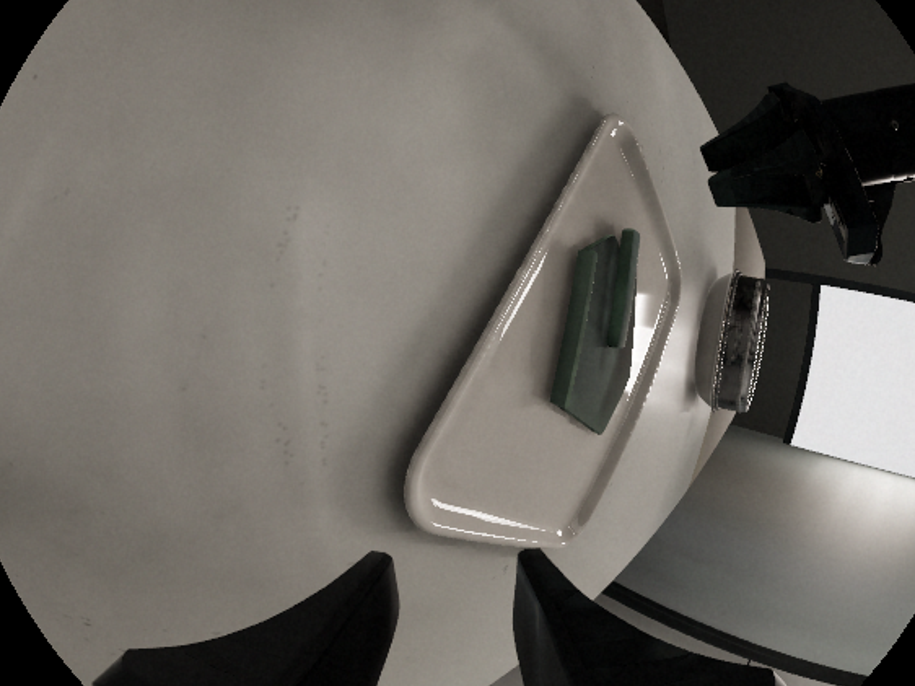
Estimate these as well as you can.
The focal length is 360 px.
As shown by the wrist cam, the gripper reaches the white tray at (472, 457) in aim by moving up.
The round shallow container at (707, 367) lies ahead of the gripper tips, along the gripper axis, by 12.4 in.
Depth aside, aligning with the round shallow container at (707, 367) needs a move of 12.1 in to the right and 1.1 in up.
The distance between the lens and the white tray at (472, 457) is 6.2 in.
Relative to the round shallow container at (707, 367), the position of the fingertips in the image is lower.
